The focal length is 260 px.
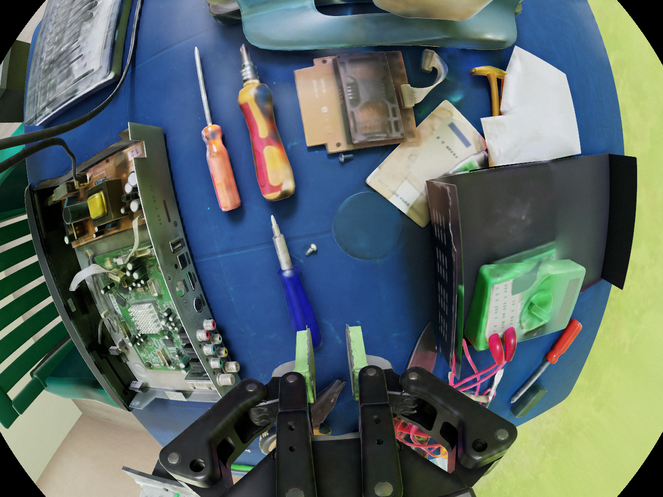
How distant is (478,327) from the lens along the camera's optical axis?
181 mm

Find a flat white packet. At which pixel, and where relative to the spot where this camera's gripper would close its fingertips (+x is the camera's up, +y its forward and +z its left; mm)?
(532, 96), offset (173, -20, -155)

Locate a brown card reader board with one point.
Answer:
(377, 97)

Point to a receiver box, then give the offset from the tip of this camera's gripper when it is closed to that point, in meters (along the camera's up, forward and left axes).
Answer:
(132, 348), offset (-0.049, 0.053, 0.210)

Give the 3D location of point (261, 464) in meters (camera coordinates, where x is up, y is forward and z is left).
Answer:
(-0.075, 0.066, 0.024)

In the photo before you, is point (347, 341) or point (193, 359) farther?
point (193, 359)

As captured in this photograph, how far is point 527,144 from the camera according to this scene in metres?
0.146

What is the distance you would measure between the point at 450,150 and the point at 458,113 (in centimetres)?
3.0

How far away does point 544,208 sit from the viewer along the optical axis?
17.3cm

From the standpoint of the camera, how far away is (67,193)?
0.442 feet

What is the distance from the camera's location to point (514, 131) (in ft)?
0.469

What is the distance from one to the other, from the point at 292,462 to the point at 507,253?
0.210 metres

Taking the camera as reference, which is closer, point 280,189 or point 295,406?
point 295,406

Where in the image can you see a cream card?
[400,177]

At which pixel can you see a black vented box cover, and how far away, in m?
[581,217], 0.176 m

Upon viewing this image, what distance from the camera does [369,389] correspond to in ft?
0.318

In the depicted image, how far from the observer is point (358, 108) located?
0.146 metres

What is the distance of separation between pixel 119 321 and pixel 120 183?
142mm

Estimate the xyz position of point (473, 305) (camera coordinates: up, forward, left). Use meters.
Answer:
(-0.047, 0.191, -0.117)

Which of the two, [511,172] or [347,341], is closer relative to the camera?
[347,341]

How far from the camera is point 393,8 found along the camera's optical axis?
89 millimetres

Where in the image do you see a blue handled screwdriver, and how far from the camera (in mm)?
[292,291], 175 mm

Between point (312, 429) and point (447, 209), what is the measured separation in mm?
139
